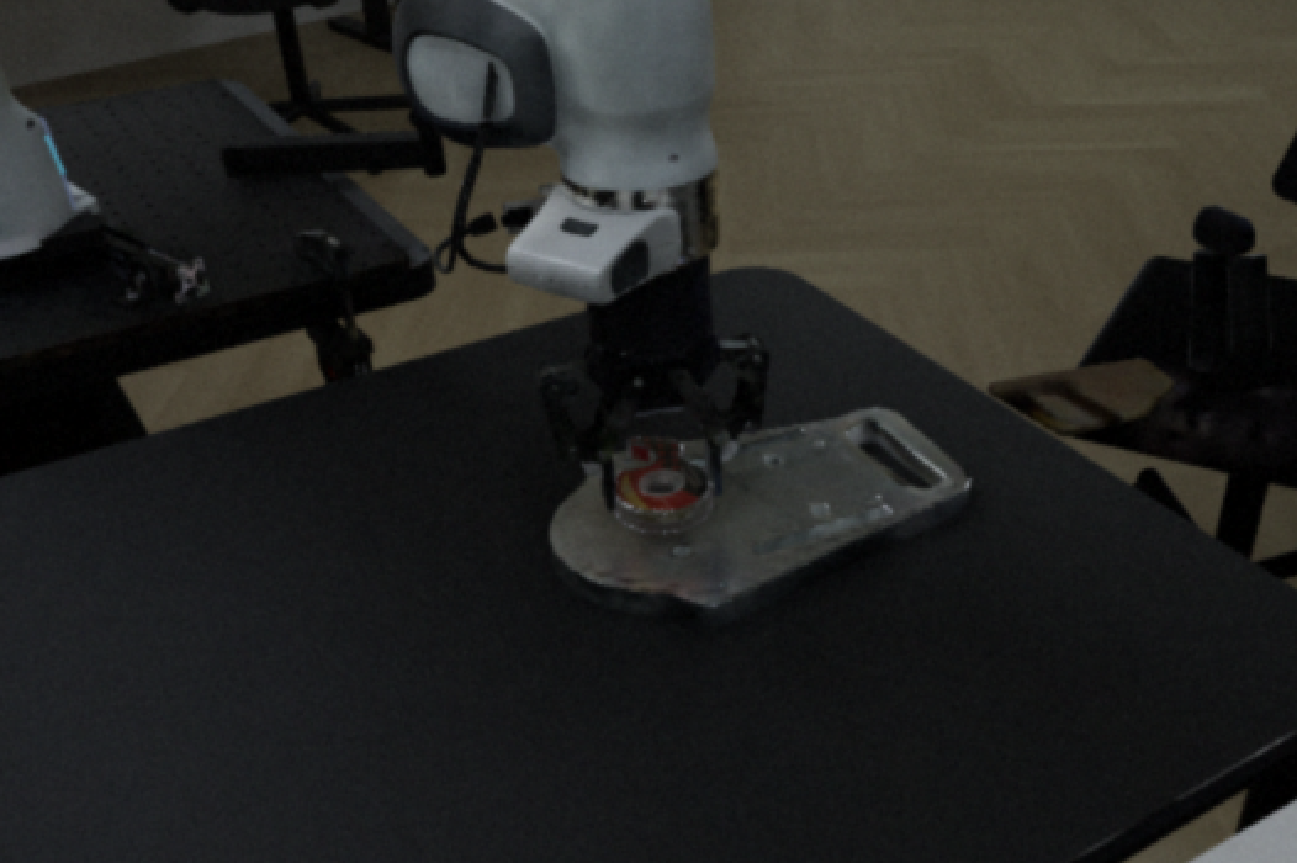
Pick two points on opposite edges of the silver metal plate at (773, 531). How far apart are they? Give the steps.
Real size ≈ 29.2 cm
Edges: (559, 577), (963, 466)
Size in pixels = √((963 - 559)² + (577 - 466)²) = 419 px
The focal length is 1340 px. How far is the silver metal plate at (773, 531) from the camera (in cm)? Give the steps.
Distance = focal length × real size / size in pixels = 1340 × 29.2 / 419 = 93.4 cm
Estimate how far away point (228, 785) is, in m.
0.729
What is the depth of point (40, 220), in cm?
107.5
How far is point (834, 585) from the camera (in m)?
0.859
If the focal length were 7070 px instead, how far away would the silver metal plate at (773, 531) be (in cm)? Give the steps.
Distance = focal length × real size / size in pixels = 7070 × 29.2 / 419 = 492.7 cm
